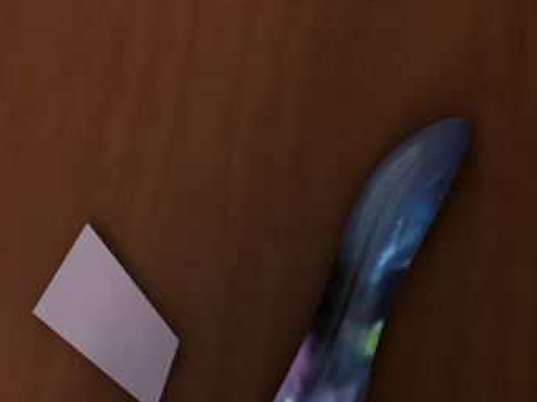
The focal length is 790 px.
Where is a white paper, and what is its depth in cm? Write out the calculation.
Position in the image: (75, 298)
Edges: (59, 268), (173, 362)
Apparent span = √((173 - 59)² + (362 - 268)²) = 148 px
Actual span ≈ 7.3 cm
Distance = focal length · actual span / apparent span = 790 · 7.3 / 148 = 39.0 cm
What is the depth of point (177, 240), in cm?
38.8
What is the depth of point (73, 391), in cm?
36.5
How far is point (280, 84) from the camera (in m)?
0.415
